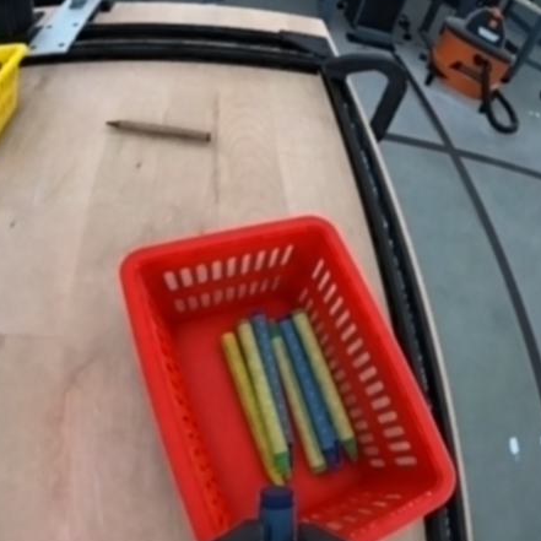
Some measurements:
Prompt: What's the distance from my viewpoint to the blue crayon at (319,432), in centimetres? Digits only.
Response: 19.6

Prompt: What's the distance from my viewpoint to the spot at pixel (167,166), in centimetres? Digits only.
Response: 29.6

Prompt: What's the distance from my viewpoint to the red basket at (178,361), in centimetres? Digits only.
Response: 21.5

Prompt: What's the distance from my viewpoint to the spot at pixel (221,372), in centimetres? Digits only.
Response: 21.7

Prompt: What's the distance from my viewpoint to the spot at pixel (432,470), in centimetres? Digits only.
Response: 15.6

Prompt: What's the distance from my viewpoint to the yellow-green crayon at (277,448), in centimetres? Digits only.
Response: 18.6

